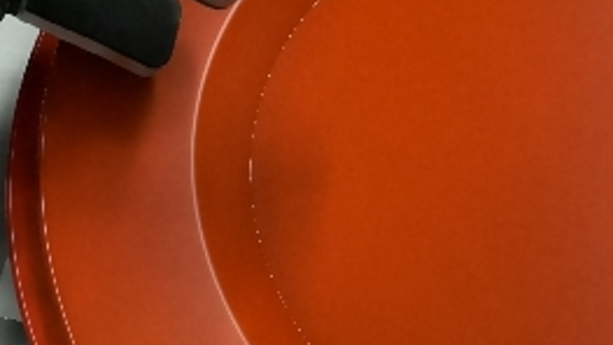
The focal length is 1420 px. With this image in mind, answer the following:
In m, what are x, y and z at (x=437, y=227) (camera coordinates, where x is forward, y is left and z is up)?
(0.341, -0.031, -0.013)

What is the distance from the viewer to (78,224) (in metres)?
0.320

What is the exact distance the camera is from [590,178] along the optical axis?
34.9cm

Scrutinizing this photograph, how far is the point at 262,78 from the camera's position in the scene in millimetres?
357

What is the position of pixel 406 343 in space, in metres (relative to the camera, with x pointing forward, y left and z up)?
(0.327, -0.022, -0.039)

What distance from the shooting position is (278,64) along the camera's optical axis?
0.361 m

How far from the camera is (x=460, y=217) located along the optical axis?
34.3 cm

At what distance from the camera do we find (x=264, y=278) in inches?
13.04

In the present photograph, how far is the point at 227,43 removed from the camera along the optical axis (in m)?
0.353

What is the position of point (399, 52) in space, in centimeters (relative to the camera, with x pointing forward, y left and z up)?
(36.4, -2.4, 3.1)

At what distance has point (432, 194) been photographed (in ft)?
1.132

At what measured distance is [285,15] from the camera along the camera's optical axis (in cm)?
36.5
